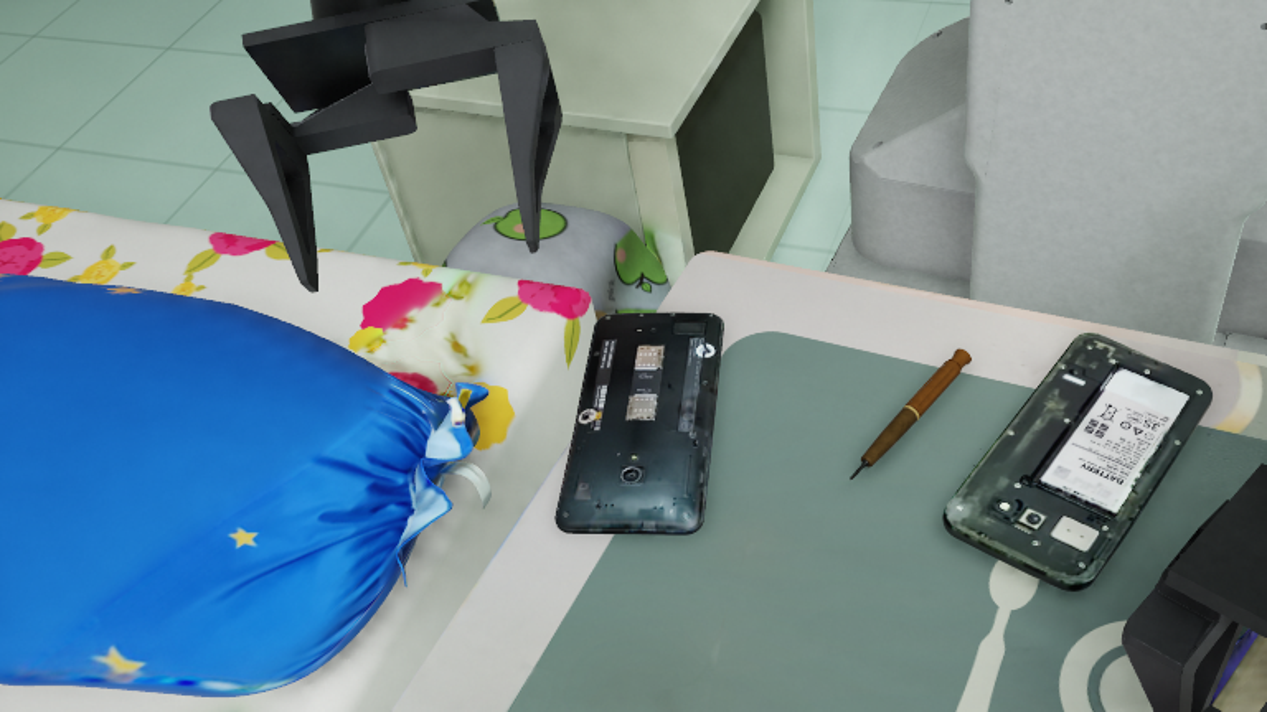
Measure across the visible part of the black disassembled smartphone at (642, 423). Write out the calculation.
Real size ≈ 7.2 cm
Endpoints: (575, 416), (714, 431)
Apparent size = √((714 - 575)² + (431 - 416)²) = 140 px
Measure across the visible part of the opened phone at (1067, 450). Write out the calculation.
Real size ≈ 7.2 cm
Endpoints: (1014, 415), (1147, 504)
Apparent size = √((1147 - 1014)² + (504 - 415)²) = 160 px
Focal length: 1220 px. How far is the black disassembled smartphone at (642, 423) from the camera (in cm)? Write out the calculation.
Distance = focal length · real size / apparent size = 1220 · 7.2 / 140 = 62.7 cm
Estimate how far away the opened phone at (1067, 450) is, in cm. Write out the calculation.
Distance = focal length · real size / apparent size = 1220 · 7.2 / 160 = 54.9 cm
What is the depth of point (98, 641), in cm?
63.0
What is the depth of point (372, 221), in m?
1.710
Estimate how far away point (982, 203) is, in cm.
82.3
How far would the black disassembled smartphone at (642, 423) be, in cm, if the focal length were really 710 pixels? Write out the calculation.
Distance = focal length · real size / apparent size = 710 · 7.2 / 140 = 36.5 cm
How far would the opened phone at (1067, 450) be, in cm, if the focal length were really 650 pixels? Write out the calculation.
Distance = focal length · real size / apparent size = 650 · 7.2 / 160 = 29.2 cm
